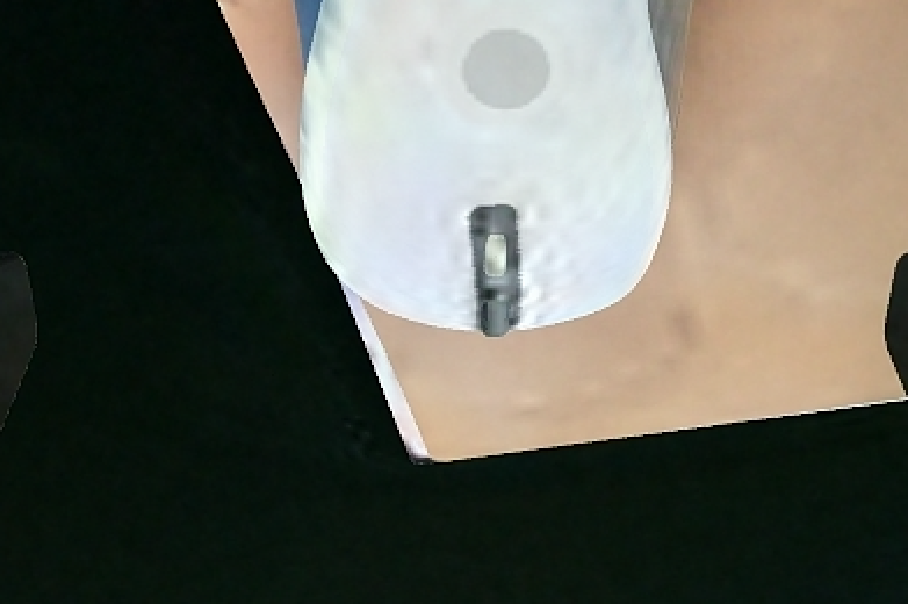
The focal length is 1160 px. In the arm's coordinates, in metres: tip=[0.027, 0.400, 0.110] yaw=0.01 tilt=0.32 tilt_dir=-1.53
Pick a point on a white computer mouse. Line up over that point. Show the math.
White computer mouse: pixel (491, 1)
Going straight down, the gripper lands at: (457, 53)
Offset right in the image ≈ 0.004 m
Offset up in the image ≈ 0.007 m
Image right, in the arm's axes = (cos(yaw), sin(yaw)) = (cos(0.01), sin(0.01)) = (1.000, 0.010)
Image up, in the arm's axes = (-sin(yaw), cos(yaw)) = (-0.010, 1.000)
Move = offset right × image right + offset up × image up = 0.004 × (1.000, 0.010) + 0.007 × (-0.010, 1.000) = (0.004, 0.007) m
Goal = tip + move = (0.027, 0.400) + (0.004, 0.007) = (0.031, 0.407) m
Distance to move = √(0.004² + 0.007²) = 0.008 m
Lined up already (within 0.02 m)? 0.008 < 0.02, so yes
